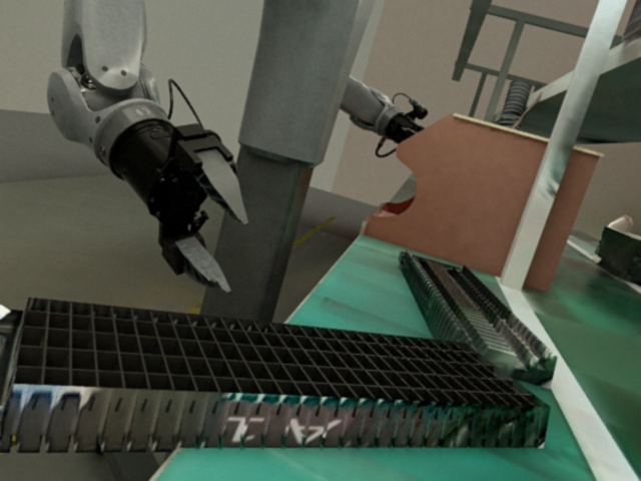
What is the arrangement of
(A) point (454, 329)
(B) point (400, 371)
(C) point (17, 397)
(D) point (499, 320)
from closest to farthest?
(C) point (17, 397) < (B) point (400, 371) < (A) point (454, 329) < (D) point (499, 320)

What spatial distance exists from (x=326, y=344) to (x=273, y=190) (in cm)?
39.7

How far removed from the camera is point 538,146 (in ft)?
3.813

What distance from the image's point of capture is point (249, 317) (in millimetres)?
887

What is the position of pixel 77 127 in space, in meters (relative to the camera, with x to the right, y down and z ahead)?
(-0.241, -0.112, 0.567)

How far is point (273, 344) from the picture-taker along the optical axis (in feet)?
1.582

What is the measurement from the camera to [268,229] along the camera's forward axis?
85.9 centimetres

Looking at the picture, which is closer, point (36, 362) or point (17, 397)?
point (17, 397)

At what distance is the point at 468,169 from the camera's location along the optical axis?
1.196 m

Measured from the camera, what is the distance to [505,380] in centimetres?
52.9

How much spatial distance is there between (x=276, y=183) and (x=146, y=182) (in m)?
0.343

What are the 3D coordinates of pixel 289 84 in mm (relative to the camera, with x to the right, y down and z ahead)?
(-43, -218, 798)

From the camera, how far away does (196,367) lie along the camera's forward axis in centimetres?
40.1

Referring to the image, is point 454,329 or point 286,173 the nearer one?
point 454,329

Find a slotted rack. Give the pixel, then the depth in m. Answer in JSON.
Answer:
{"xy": [438, 395], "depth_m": 0.464}

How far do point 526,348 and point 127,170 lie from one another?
0.477 meters

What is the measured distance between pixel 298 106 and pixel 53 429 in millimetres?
576

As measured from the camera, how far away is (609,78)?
3.490 feet
